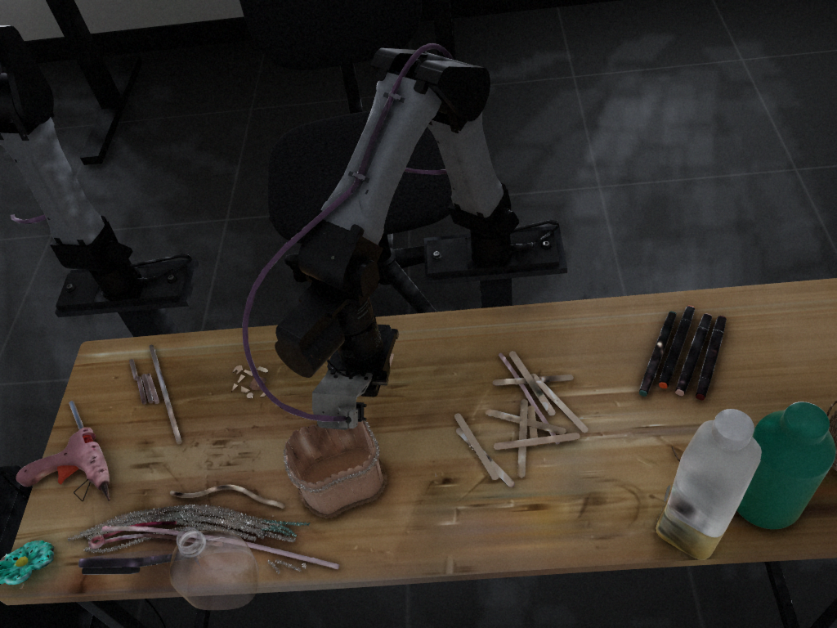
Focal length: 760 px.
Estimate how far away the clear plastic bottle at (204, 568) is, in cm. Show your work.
Real size ≈ 10.9 cm
Edge pixels: (170, 564), (258, 576)
Size in pixels = sqrt((258 - 170)^2 + (576 - 564)^2) = 89 px
Distance = focal length * real size / size in pixels = 760 * 10.9 / 89 = 93.1 cm
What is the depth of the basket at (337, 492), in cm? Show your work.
Real size ≈ 11.2 cm
Edge pixels: (292, 482), (378, 447)
Size in pixels = sqrt((378 - 292)^2 + (482 - 447)^2) = 93 px
Distance = focal length * real size / size in pixels = 760 * 11.2 / 93 = 91.5 cm
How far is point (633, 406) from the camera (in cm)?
103.5
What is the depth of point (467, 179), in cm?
102.5
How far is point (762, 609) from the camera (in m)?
1.55
